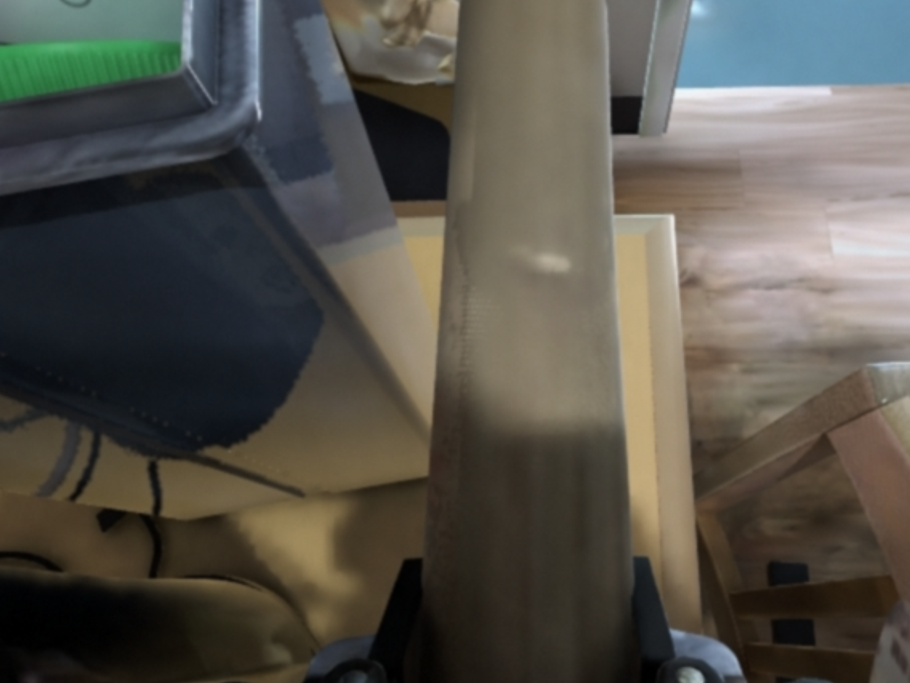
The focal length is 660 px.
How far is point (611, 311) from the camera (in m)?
0.161
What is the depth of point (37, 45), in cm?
11.3
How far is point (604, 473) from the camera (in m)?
0.142
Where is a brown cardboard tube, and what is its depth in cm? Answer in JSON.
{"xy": [519, 379], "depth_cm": 14.3}
